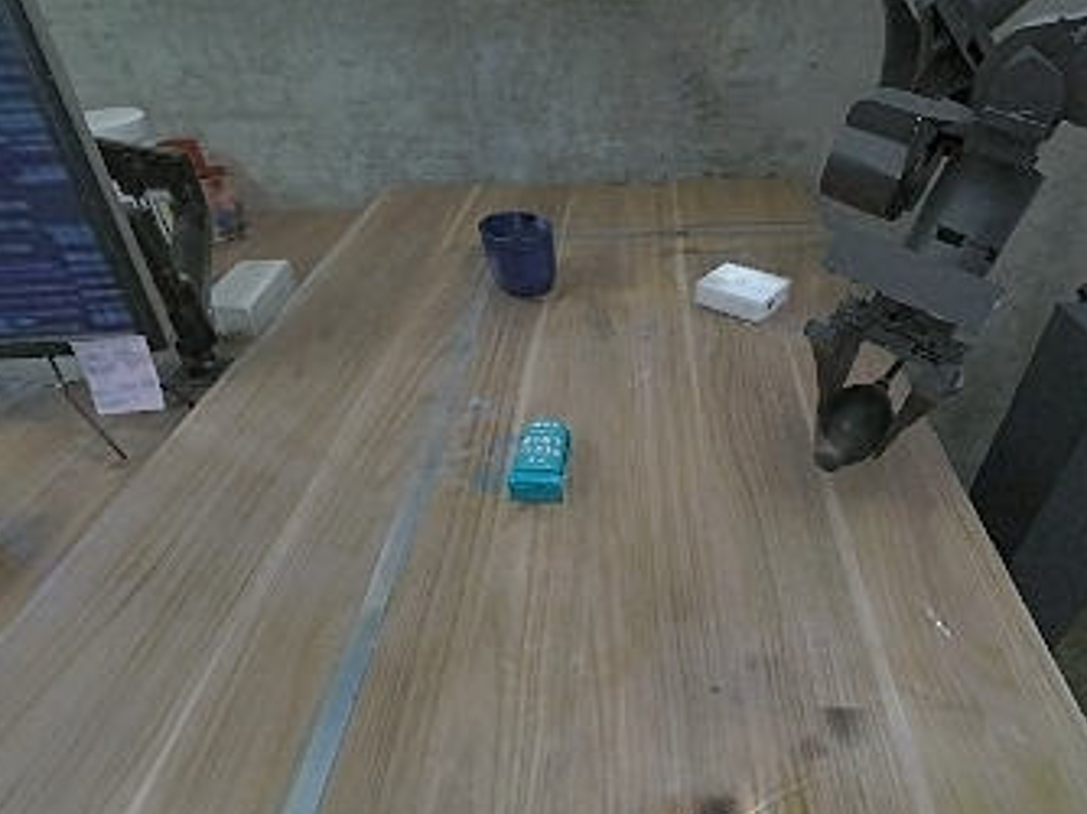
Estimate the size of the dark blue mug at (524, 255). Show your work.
True span ≈ 8.7 cm
Endpoints: (485, 255), (556, 255)
Apparent span = 556 - 485 = 71 px
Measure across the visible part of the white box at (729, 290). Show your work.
True span ≈ 10.6 cm
Endpoints: (696, 282), (783, 304)
Apparent span = sqrt((783 - 696)^2 + (304 - 282)^2) = 90 px
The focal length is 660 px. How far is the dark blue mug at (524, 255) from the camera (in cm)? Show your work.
Depth = focal length * true span / apparent span = 660 * 8.7 / 71 = 80.9 cm
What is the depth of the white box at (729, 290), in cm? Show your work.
Depth = focal length * true span / apparent span = 660 * 10.6 / 90 = 77.7 cm
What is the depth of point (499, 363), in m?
0.725
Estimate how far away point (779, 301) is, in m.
0.782
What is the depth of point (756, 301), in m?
0.746
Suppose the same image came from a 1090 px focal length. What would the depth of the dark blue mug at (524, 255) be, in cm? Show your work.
Depth = focal length * true span / apparent span = 1090 * 8.7 / 71 = 133.6 cm
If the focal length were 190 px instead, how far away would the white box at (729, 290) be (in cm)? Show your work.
Depth = focal length * true span / apparent span = 190 * 10.6 / 90 = 22.4 cm
